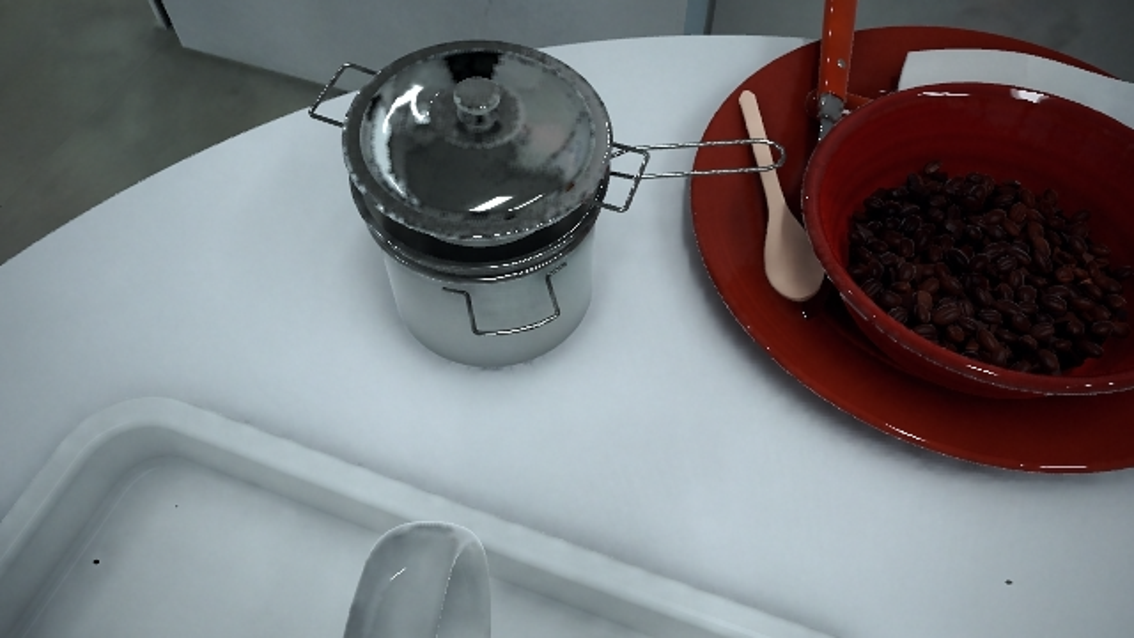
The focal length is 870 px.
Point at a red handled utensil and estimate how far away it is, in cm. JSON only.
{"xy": [844, 25], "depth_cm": 44.4}
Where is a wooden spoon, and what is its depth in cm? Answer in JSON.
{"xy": [789, 238], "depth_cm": 38.8}
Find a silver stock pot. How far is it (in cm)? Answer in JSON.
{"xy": [518, 312], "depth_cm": 34.6}
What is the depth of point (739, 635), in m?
0.288
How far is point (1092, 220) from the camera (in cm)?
39.0
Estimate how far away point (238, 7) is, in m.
1.470
